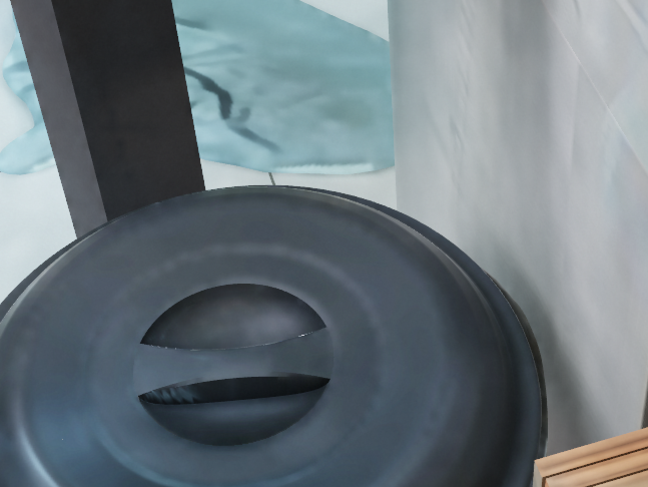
[request] Please report the distance between the lens and the round bin lid near column 383, row 407.
(A) 35 centimeters (B) 20 centimeters (C) 106 centimeters (D) 61 centimeters
[reply] C
[request] How far is the spot at column 4, row 177 from me, looking through this camera?
(A) 106 centimeters (B) 209 centimeters
[reply] B
[request] Check whether the distance from the camera to the spot at column 320, row 129 is below 300 centimeters.
(A) No (B) Yes
[reply] B
[request] Nearer to camera: the spot at column 199, row 168, or the spot at column 301, row 278?
(A) the spot at column 199, row 168 (B) the spot at column 301, row 278
[reply] B
[request] does the camera sit more than 60 centimeters from the spot at column 86, row 107
(A) Yes (B) No
[reply] A
